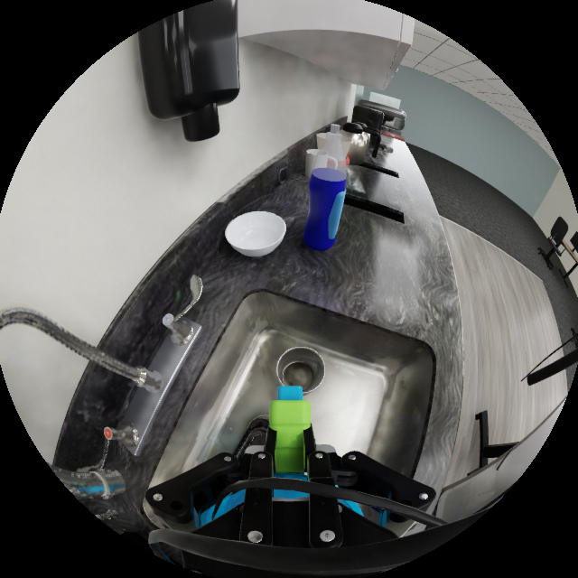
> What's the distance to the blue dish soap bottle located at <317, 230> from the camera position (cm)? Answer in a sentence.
It's about 40.9cm away.
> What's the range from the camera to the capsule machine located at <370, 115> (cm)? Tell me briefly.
Estimated at 82.8cm.
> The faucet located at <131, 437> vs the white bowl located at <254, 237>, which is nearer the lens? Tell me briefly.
The faucet, I think.
